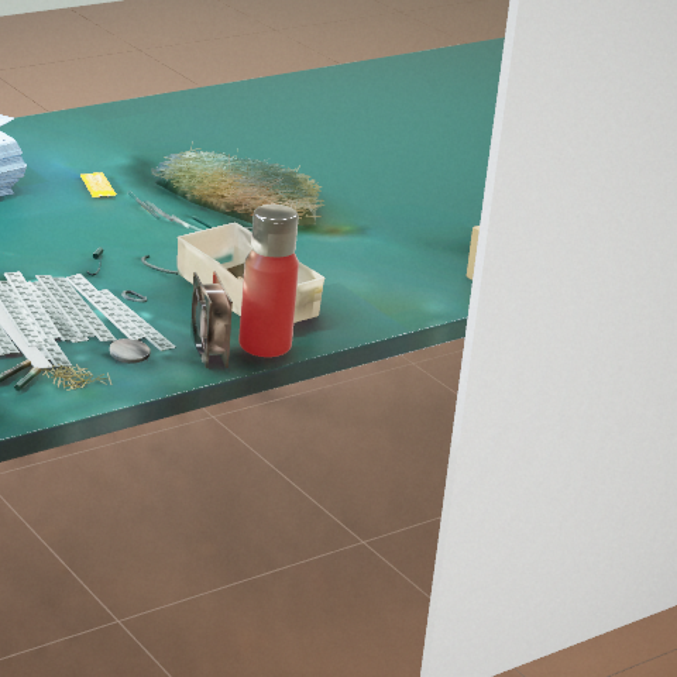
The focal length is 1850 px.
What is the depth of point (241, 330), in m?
3.09
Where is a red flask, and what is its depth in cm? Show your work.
Pixel: (260, 294)
Opposite edges: (264, 356), (276, 204)
Apparent size = sqrt((276 - 264)^2 + (356 - 204)^2) = 152 px
Physical size: about 25.5 cm
Distance from the camera = focal length * physical size / apparent size = 1850 * 25.5 / 152 = 310.4 cm
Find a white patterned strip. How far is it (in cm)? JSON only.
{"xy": [161, 340], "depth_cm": 311.7}
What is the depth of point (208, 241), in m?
3.37
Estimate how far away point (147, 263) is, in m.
3.38
